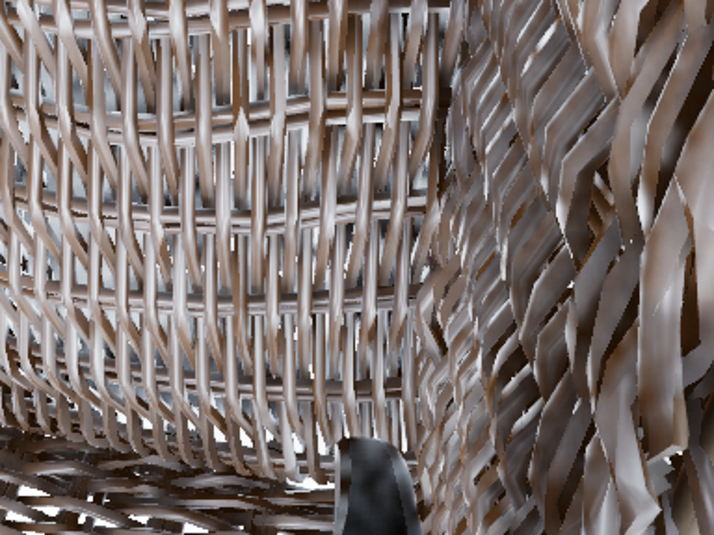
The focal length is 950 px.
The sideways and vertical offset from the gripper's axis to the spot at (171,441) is 5.6 centimeters left and 5.6 centimeters down.
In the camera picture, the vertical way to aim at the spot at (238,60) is up.
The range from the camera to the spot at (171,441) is 22.5 centimeters.
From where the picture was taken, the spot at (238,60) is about 16.0 centimeters away.
